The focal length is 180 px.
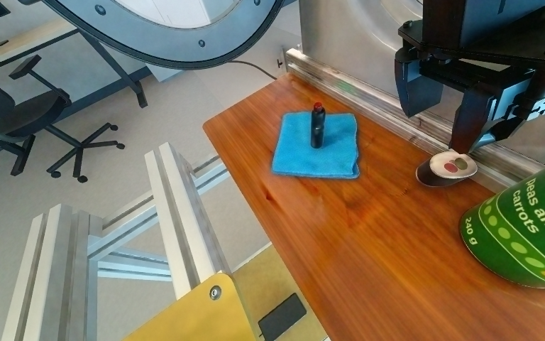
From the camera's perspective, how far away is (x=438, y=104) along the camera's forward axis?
17.9 cm

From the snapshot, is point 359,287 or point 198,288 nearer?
point 198,288

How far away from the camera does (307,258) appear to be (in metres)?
0.18

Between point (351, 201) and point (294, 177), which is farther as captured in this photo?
point (294, 177)

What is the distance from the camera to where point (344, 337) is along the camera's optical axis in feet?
0.47

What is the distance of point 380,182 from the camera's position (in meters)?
0.20

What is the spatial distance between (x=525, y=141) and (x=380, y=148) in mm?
105

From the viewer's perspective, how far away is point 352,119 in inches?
9.88

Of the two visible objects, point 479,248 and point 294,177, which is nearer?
point 479,248

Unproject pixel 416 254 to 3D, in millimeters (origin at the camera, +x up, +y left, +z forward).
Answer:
(-74, -127, 161)

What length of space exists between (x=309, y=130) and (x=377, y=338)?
0.721 feet

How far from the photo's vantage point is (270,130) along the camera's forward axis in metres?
0.28

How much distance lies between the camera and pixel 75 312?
186 mm

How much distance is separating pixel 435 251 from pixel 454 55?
15.3 centimetres

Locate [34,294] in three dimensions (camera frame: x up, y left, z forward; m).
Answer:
(-0.120, 0.231, 0.177)

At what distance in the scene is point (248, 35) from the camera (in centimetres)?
21.4

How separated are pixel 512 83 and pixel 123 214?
0.42m
